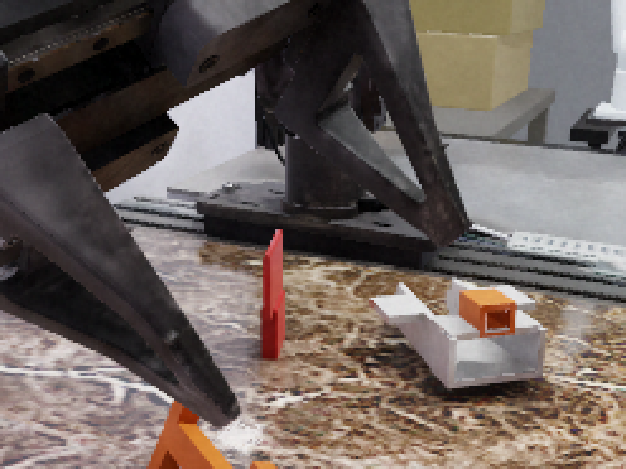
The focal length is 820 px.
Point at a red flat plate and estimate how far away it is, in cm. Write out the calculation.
Position in the image: (273, 318)
Opposite edges: (272, 235), (272, 360)
Apparent size = 360 - 235 = 125 px
True size ~ 6.7 cm
Distance from the camera = focal length * true size / apparent size = 820 * 6.7 / 125 = 44.0 cm
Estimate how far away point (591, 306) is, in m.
0.528
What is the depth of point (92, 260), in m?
0.170
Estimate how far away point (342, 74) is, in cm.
24.5
